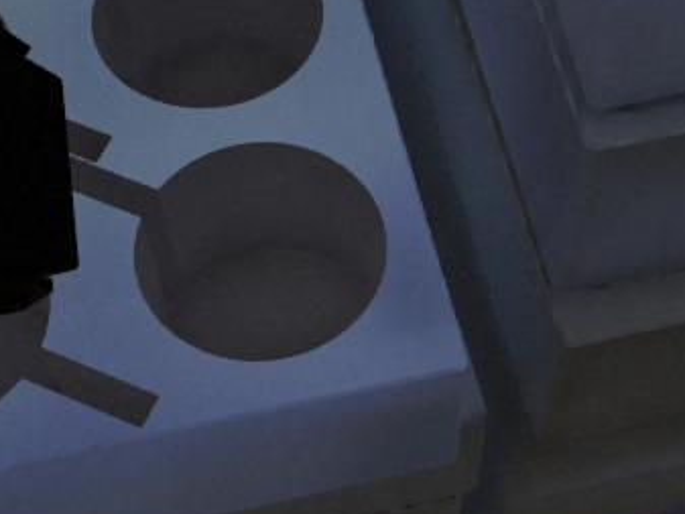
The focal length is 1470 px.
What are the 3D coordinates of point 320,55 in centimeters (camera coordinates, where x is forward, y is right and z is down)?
(35.4, -0.5, -4.8)

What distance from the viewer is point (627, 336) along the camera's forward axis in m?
0.315

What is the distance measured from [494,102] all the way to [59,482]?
12.9 cm

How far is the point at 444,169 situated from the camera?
41.5cm

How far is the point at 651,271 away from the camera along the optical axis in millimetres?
318

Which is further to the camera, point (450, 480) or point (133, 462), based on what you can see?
point (450, 480)

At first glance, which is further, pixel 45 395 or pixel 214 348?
pixel 214 348

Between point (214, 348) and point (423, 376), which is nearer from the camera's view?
point (423, 376)

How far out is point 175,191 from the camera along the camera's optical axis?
344mm

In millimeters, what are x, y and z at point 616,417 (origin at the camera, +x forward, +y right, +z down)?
(358, 67, 39)

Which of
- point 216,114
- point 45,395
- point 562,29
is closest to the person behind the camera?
point 562,29

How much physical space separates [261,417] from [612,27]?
116 mm

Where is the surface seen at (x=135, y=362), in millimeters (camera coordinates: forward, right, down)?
(315, -44, 23)

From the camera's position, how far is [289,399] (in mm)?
311

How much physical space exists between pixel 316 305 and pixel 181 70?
8.4cm

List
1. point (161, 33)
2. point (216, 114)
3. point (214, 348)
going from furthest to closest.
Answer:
point (161, 33) > point (214, 348) > point (216, 114)

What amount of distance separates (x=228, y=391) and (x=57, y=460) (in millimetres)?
38

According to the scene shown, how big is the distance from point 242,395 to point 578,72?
0.099m

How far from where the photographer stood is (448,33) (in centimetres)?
36.9

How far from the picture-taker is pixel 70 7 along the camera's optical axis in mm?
362

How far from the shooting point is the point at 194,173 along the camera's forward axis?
1.129 ft

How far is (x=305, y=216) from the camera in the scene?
1.212 feet
